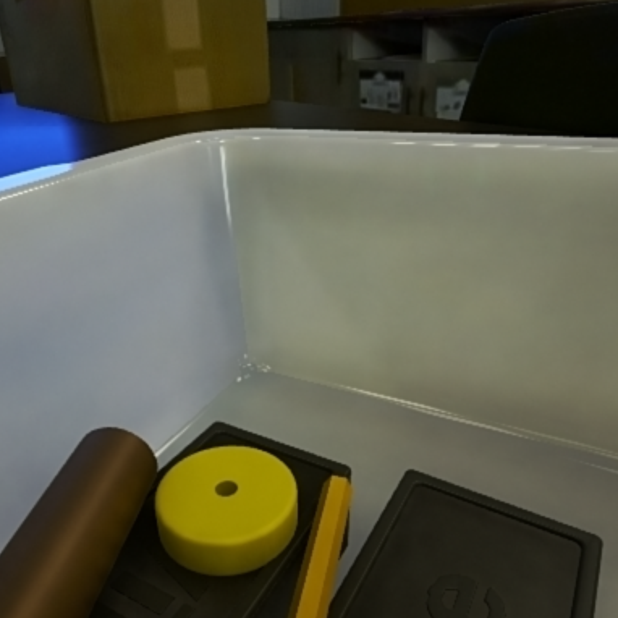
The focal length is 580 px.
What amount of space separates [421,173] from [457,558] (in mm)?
130

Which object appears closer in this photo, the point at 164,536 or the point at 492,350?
the point at 164,536

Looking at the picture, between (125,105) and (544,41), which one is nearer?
(544,41)

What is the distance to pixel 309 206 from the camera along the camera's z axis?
231 millimetres

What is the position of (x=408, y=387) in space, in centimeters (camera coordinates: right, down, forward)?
(3.9, 3.1, 23.2)

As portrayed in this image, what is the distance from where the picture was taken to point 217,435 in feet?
0.568

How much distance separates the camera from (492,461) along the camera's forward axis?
20.5 centimetres

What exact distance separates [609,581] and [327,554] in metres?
0.088

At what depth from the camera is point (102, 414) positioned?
0.621 ft

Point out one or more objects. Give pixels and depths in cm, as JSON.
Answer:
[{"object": "yellow disc", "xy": [237, 502], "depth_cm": 13.2}]

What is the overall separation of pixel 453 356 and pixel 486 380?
0.014 metres

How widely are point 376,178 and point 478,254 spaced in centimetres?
4.6

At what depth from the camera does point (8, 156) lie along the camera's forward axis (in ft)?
2.607

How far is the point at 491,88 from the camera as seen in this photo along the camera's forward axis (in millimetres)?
912

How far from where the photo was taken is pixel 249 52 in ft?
3.933

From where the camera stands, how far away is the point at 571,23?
0.797 m

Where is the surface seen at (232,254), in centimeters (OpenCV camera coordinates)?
(-3.3, -2.3, 24.5)

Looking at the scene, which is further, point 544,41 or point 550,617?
point 544,41
